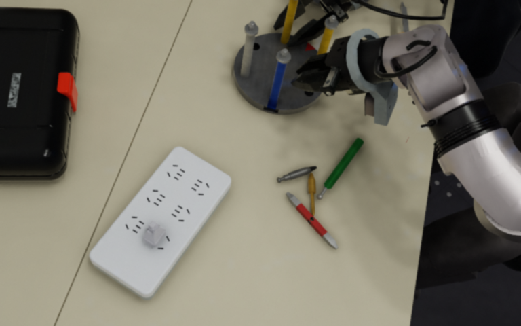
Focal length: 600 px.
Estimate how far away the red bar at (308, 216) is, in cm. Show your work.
Physical size ≈ 9.5 cm
Edges: (286, 192), (337, 248)
Size in the image = √((337 - 286)² + (248 - 192)²) = 76 px
Distance = focal length · physical size / size in the image = 600 · 9.5 / 76 = 75.0 cm
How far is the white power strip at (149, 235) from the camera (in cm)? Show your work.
Physical size ≈ 18.2 cm
Edges: (116, 281), (204, 160)
Size in the image = √((204 - 116)² + (281 - 160)²) = 150 px
Distance = focal length · physical size / size in the image = 600 · 18.2 / 150 = 72.8 cm
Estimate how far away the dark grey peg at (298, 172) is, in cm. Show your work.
Physical size ≈ 5.8 cm
Edges: (276, 180), (316, 167)
Size in the image = √((316 - 276)² + (180 - 167)²) = 42 px
Distance = focal length · physical size / size in the image = 600 · 5.8 / 42 = 82.9 cm
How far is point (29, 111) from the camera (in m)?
0.725
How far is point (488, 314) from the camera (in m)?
1.540
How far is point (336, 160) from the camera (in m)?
0.814
